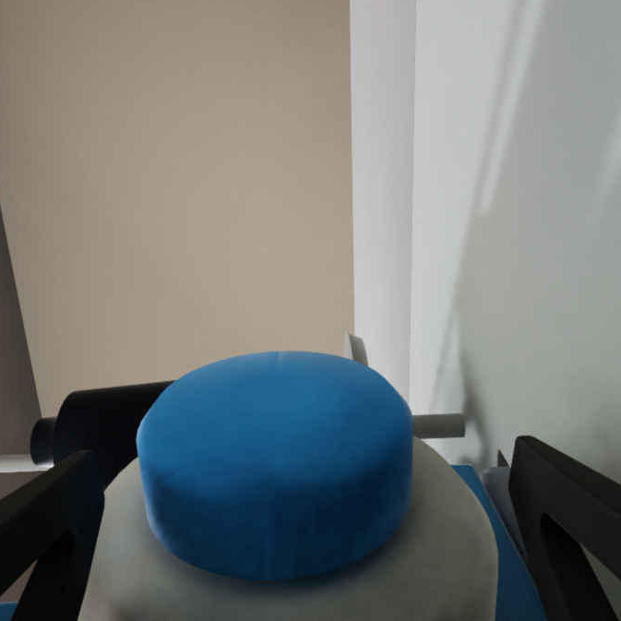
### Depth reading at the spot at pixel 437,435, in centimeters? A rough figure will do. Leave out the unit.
28

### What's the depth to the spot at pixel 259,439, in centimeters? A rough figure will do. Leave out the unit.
11

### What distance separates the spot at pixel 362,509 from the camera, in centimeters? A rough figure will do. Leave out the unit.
11

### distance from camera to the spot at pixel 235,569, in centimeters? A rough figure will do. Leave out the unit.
10

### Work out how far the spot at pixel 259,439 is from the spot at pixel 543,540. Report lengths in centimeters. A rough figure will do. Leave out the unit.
5

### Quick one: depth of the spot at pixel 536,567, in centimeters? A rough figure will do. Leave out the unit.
10

